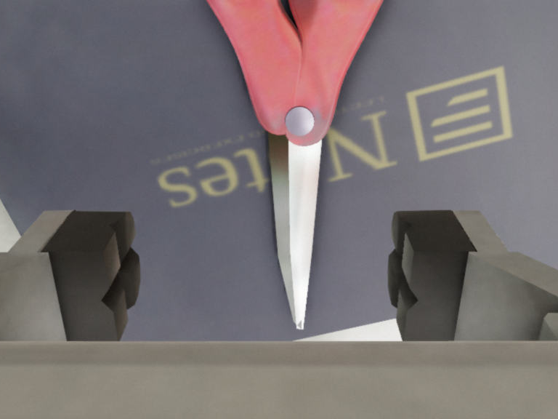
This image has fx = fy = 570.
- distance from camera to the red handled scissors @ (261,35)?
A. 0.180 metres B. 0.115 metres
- A. 0.180 metres
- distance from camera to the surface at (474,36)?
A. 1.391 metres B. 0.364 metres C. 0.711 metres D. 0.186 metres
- D. 0.186 metres
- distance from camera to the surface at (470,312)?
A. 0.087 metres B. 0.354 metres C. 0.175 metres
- A. 0.087 metres
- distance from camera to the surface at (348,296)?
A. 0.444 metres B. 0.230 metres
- B. 0.230 metres
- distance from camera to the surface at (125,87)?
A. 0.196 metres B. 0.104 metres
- A. 0.196 metres
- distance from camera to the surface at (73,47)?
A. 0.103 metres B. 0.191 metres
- B. 0.191 metres
